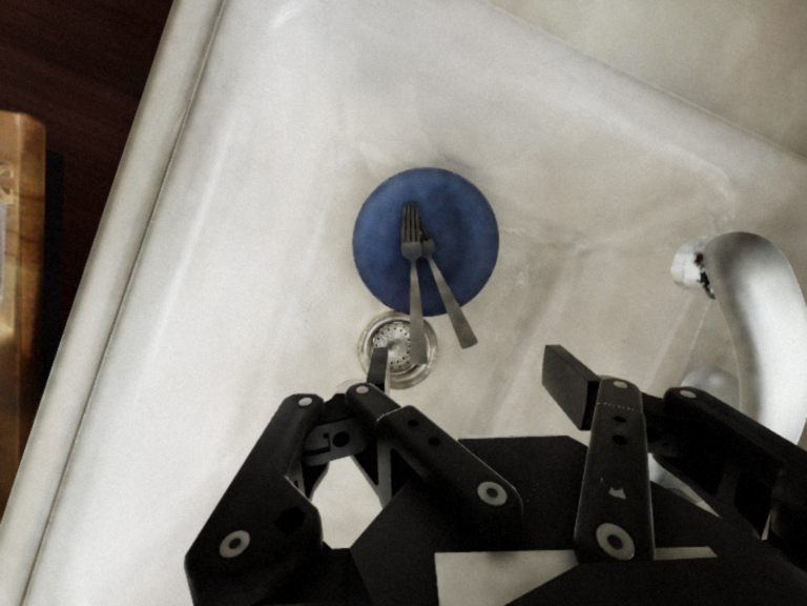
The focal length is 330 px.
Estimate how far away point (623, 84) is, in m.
0.243
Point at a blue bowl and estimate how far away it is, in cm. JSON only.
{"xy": [435, 192], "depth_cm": 41.1}
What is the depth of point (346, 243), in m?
0.439
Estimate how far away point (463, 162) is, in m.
0.365
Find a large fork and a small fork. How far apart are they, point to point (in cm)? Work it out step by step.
Large fork: pixel (410, 248), depth ≈ 42.3 cm
Small fork: pixel (449, 301), depth ≈ 39.1 cm
Gap in the image plane ≈ 8.2 cm
Depth gap = 42.3 − 39.1 = 3.2 cm
Distance = √(gap in the image plane² + depth gap²) = √(8.2² + 3.2²) = 8.8 cm
